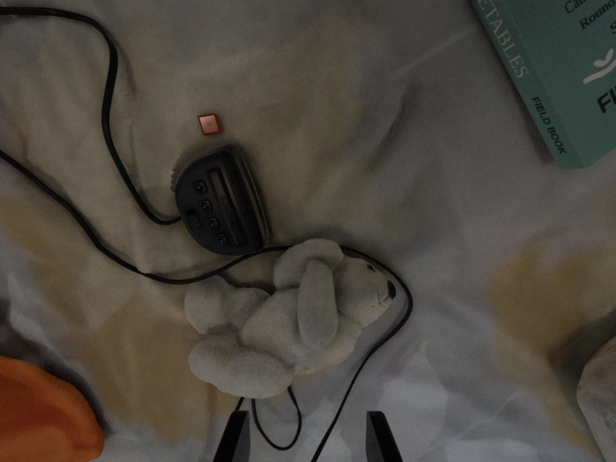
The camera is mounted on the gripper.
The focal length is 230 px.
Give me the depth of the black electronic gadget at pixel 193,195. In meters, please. Estimated at 0.187 m.
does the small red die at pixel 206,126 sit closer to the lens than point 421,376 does Yes
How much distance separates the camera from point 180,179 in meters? About 0.184 m.
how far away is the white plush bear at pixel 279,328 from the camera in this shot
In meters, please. I'd estimate 0.198 m.
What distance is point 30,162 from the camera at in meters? Looks like 0.201 m.
